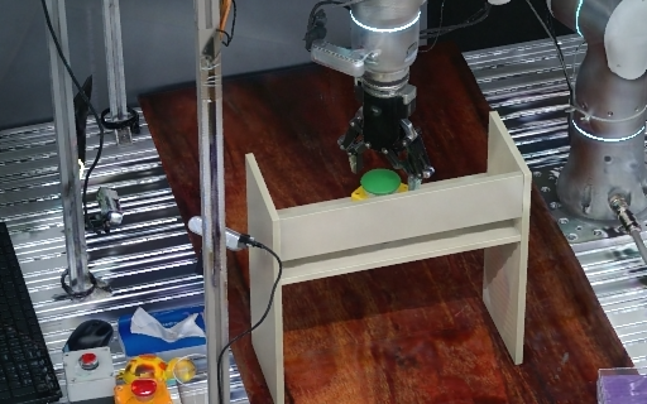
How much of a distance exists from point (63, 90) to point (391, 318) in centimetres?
66.1

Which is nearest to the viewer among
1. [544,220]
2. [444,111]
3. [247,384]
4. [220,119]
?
[220,119]

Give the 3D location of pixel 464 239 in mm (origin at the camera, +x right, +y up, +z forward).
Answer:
(215, -57, 3827)

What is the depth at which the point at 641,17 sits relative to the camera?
4015 mm

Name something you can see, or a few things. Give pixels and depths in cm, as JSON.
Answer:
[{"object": "cream wooden shelf", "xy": [329, 229], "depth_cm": 372.5}]

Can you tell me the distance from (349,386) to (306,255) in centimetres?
31.3

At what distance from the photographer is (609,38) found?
4019 mm

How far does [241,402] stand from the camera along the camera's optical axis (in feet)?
12.977

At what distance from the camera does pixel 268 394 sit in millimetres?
3953

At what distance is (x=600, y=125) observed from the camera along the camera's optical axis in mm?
4148

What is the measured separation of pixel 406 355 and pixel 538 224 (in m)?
0.395

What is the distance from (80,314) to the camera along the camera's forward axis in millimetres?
4128

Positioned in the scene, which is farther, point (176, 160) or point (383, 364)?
point (176, 160)

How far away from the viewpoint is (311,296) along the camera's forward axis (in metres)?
4.141

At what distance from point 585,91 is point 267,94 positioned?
0.707 metres

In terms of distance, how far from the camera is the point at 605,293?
13.568 ft

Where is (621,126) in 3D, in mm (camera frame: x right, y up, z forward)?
(491, 124, 4146)
